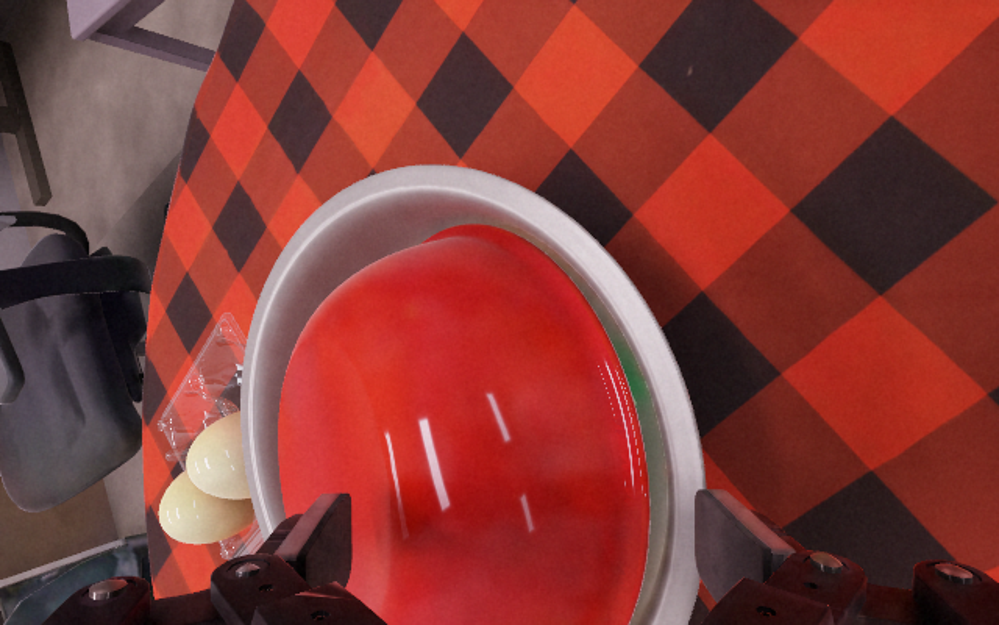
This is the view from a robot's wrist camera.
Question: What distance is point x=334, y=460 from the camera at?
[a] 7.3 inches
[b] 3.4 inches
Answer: a

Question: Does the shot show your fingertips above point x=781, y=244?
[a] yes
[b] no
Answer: b

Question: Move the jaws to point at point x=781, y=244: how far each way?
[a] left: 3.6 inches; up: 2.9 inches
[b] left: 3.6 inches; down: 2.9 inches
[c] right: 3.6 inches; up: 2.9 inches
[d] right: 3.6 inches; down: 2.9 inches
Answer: c

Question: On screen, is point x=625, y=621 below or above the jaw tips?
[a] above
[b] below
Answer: b

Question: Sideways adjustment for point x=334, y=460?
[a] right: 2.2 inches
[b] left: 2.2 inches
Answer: b

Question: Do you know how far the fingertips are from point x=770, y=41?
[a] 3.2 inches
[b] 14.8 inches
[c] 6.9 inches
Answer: c

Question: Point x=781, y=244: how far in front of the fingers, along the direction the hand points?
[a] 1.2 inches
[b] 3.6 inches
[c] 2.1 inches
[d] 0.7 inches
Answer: c

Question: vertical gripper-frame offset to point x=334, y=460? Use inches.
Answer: up: 0.3 inches

